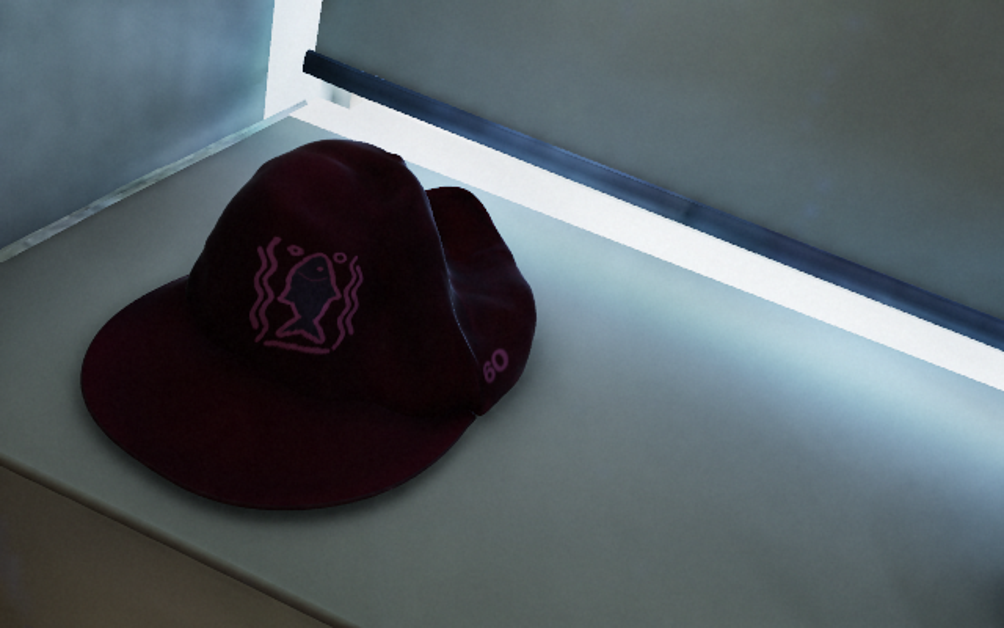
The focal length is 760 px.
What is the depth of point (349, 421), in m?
0.382
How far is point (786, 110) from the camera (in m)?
0.536
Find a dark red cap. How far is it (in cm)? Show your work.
Pixel: (319, 319)
Opposite edges: (210, 235), (437, 460)
Size in the image = sqrt((437 - 210)**2 + (460 - 235)**2) = 320 px
Actual size ~ 17.3 cm
Depth = focal length * actual size / size in the image = 760 * 17.3 / 320 = 41.1 cm
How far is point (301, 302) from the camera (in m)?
0.387
